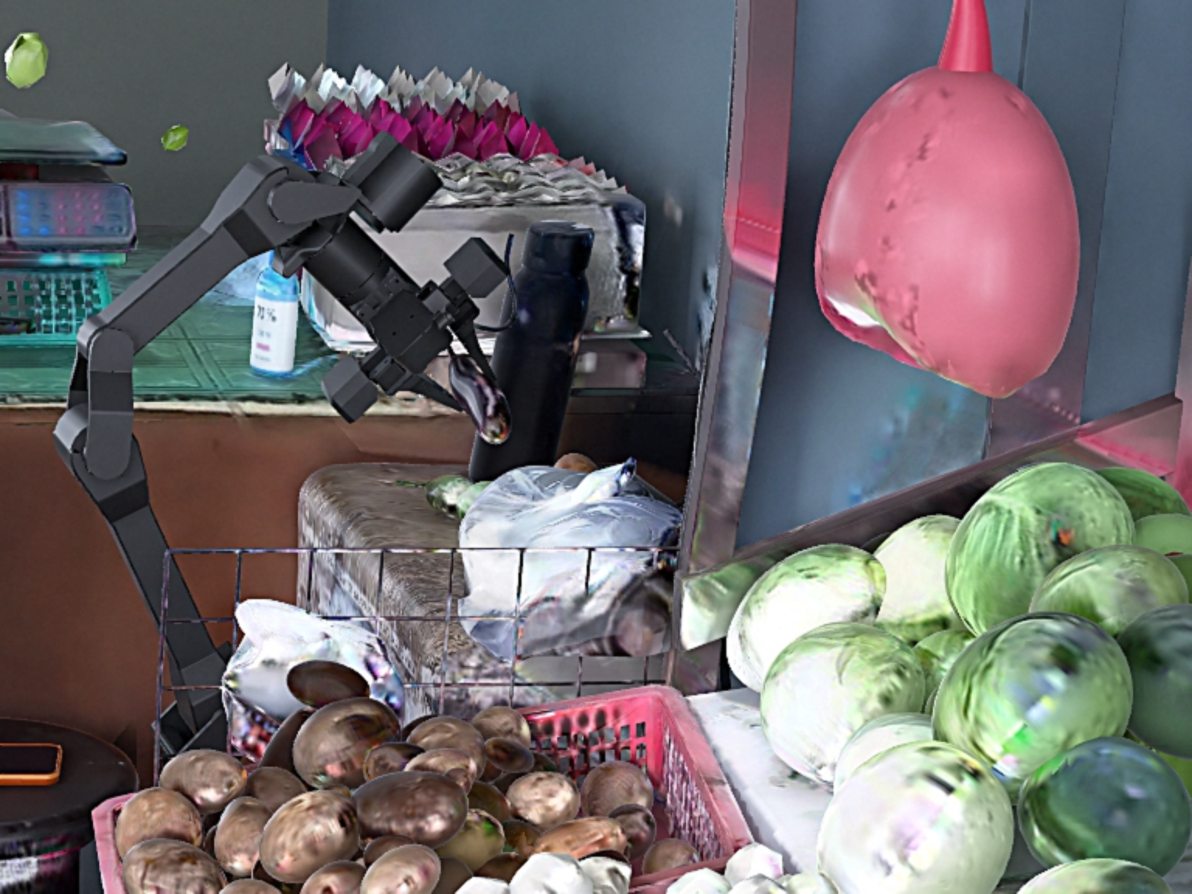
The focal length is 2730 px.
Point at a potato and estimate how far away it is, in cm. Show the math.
Pixel: (289, 832)
Opposite edges: (260, 859), (356, 811)
Size in pixels = sqrt((356 - 260)^2 + (859 - 811)^2) = 107 px
True size ≈ 7.3 cm
Depth = focal length * true size / size in pixels = 2730 * 7.3 / 107 = 186.3 cm
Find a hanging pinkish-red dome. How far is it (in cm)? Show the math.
Pixel: (910, 182)
Opposite edges: (846, 142), (1079, 236)
Size in pixels = sqrt((1079 - 846)^2 + (236 - 142)^2) = 251 px
True size ≈ 18.5 cm
Depth = focal length * true size / size in pixels = 2730 * 18.5 / 251 = 201.2 cm
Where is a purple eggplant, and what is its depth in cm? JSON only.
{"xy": [469, 382], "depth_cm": 233.0}
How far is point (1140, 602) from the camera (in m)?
1.809
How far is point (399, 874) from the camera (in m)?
1.799
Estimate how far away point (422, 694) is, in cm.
222.3
